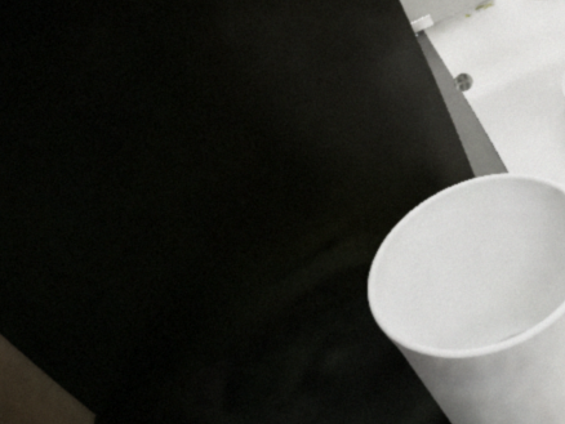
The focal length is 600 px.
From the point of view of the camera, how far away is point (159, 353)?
1.030 feet

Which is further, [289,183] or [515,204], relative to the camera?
[289,183]

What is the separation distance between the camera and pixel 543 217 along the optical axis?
18.8 cm

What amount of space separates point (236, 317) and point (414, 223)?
0.134 meters

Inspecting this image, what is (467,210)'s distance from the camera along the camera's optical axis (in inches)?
7.94

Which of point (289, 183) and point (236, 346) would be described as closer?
point (289, 183)

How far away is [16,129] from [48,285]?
85 mm

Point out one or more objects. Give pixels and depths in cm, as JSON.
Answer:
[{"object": "white mug", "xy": [485, 340], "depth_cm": 23.4}]

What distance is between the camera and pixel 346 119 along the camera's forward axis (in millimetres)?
249

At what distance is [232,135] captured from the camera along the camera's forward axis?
24.8 centimetres

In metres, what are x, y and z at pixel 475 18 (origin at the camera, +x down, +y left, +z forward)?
(-0.227, -0.223, 0.655)

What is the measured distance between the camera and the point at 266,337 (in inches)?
12.37

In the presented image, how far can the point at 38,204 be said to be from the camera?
10.08 inches

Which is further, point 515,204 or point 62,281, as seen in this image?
point 62,281

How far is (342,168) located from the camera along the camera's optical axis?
26.2 cm

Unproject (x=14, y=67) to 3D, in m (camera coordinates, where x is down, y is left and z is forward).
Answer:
(-0.059, 0.107, 0.221)

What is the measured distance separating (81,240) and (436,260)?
160 mm

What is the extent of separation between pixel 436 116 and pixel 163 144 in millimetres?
117
